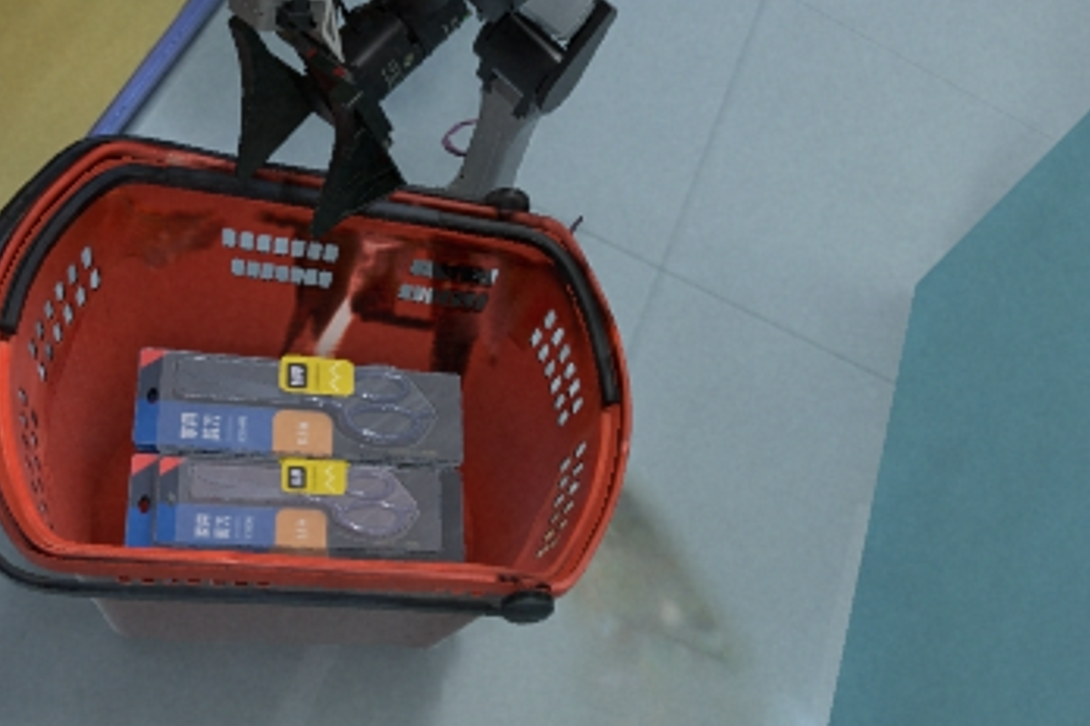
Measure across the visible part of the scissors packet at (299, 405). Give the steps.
True size ≈ 9.4 cm
Edges: (297, 453), (302, 357)
Size in the image = √((302 - 297)² + (453 - 357)²) = 96 px
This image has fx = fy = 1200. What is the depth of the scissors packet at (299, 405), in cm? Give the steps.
Depth = focal length × true size / size in the image = 1200 × 9.4 / 96 = 117.5 cm
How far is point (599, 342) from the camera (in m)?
1.054
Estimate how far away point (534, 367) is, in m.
1.160
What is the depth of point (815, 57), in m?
1.921
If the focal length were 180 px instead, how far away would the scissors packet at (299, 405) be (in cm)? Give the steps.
Depth = focal length × true size / size in the image = 180 × 9.4 / 96 = 17.6 cm
